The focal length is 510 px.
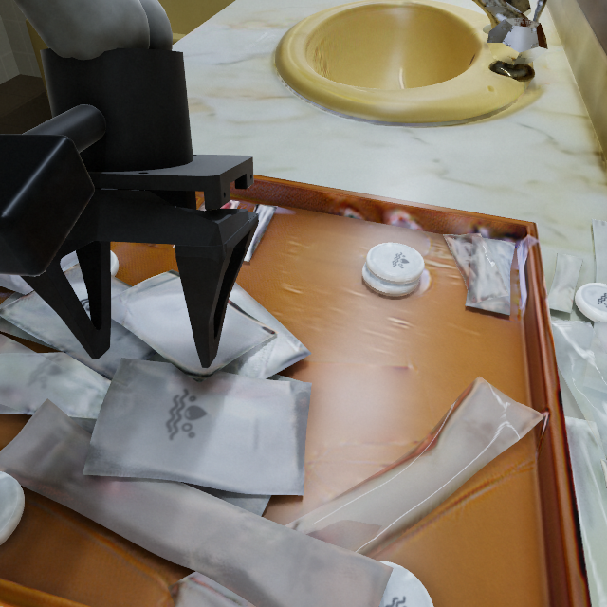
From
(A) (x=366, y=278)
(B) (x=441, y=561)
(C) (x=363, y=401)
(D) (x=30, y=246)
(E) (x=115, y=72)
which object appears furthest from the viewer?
(A) (x=366, y=278)

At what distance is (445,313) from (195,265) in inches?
8.38

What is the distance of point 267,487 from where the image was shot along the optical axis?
0.255 meters

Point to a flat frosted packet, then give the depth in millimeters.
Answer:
(250, 456), 264 millimeters

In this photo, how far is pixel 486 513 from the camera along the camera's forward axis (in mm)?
259

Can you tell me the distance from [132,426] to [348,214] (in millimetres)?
263

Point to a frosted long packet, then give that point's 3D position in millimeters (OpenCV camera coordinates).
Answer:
(497, 427), at (107, 68, 283)

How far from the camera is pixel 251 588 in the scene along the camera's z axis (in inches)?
8.32

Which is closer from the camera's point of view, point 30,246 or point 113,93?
point 30,246

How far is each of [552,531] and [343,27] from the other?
89.3cm

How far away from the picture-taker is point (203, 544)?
0.741 feet

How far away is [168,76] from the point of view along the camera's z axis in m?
0.206

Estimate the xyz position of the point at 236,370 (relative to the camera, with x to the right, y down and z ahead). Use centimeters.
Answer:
(-4.0, 4.0, 30.5)

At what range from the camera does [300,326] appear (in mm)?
349

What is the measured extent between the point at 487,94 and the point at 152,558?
0.613 m

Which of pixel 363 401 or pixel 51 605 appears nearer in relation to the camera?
pixel 51 605

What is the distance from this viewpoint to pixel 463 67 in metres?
0.831

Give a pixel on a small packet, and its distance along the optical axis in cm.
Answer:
(567,273), 39.8 cm

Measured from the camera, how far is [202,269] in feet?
0.699

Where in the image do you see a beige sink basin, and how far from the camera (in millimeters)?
(402, 45), 965 millimeters

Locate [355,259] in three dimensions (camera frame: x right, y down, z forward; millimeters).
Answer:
(41, -35, 405)
